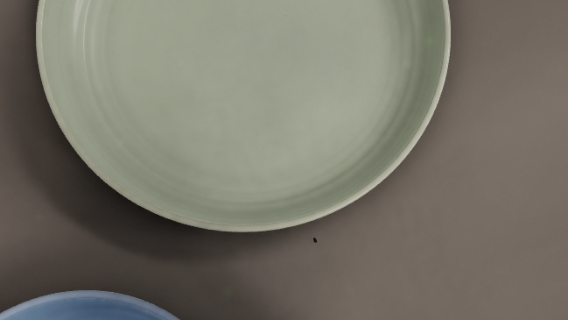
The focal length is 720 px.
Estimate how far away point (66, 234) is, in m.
0.351
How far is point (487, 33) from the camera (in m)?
0.380
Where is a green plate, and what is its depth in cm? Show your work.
Position in the image: (319, 62)
Edges: (38, 67), (447, 67)
Apparent size = 447 - 38 = 409 px
Real size ≈ 19.7 cm
Distance = focal length * real size / apparent size = 720 * 19.7 / 409 = 34.7 cm
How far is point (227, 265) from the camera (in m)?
0.352
